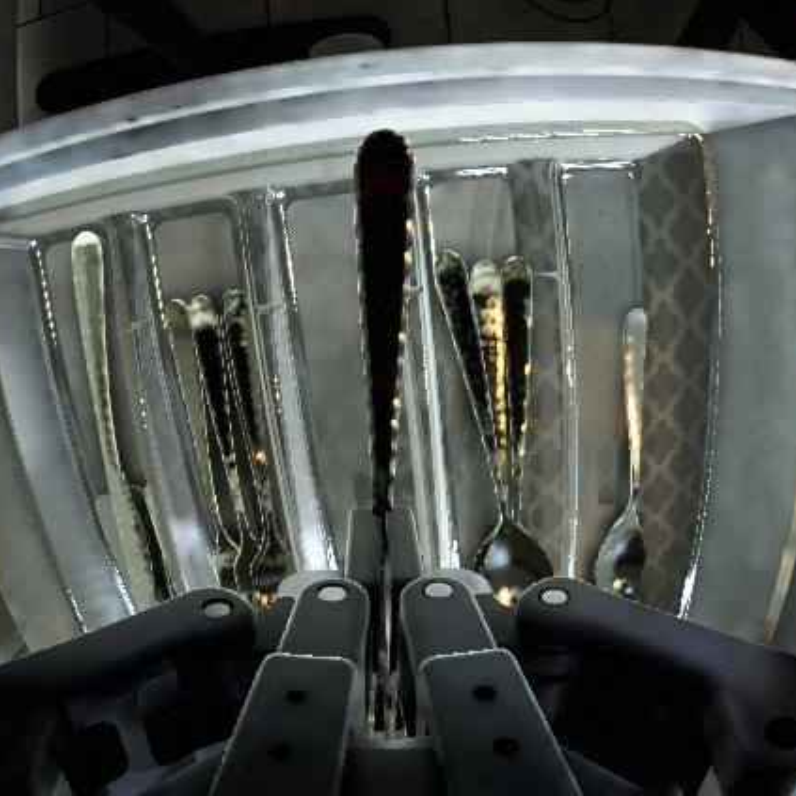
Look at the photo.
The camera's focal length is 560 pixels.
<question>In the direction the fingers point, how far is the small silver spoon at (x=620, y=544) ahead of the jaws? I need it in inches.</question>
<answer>5.5 inches</answer>
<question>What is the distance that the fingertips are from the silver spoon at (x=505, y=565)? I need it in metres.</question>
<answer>0.169 metres</answer>
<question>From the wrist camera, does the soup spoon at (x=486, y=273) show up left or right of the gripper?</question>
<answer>right</answer>
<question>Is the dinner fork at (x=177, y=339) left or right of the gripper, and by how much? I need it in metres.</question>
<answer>left by 0.094 metres</answer>
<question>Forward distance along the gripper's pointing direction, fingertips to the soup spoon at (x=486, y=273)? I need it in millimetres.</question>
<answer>126 millimetres</answer>
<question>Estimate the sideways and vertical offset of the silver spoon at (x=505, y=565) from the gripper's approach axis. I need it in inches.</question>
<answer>right by 2.6 inches, then down by 3.3 inches</answer>
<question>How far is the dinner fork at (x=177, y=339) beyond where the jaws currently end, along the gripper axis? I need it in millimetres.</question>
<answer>129 millimetres</answer>
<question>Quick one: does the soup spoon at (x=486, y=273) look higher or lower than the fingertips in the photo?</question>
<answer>higher</answer>
